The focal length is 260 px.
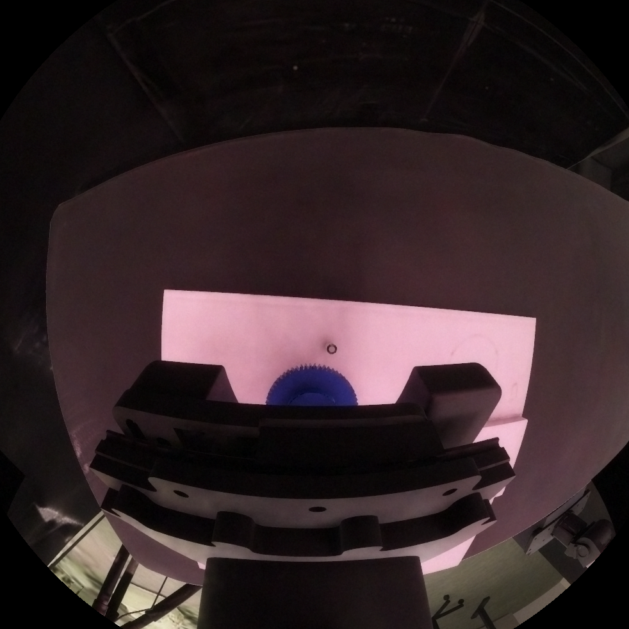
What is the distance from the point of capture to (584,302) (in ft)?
0.709

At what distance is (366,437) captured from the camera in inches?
1.43

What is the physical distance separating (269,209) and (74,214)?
27.2 cm

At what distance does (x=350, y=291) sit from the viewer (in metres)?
0.214

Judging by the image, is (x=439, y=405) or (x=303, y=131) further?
(x=303, y=131)

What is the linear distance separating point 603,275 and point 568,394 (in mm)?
209

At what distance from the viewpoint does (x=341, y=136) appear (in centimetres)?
21.0

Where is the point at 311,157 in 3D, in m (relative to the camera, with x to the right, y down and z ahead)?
(-0.003, -0.148, 0.211)

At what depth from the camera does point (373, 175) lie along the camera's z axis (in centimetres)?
21.3

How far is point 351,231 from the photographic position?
0.214 metres

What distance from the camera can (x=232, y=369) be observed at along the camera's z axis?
20.8cm

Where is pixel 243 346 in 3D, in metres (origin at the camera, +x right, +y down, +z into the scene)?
(-0.059, 0.027, 0.208)

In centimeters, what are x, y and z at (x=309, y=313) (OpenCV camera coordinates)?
(-0.4, -0.1, 20.8)

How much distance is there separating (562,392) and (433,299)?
0.253 meters

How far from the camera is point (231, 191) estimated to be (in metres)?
0.212

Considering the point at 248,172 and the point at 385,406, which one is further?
the point at 248,172

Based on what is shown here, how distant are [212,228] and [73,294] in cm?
20.6

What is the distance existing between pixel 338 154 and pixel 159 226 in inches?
7.42

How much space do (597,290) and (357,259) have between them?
15.66 inches

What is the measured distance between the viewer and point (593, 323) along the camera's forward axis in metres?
0.216

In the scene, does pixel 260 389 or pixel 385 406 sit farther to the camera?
pixel 260 389
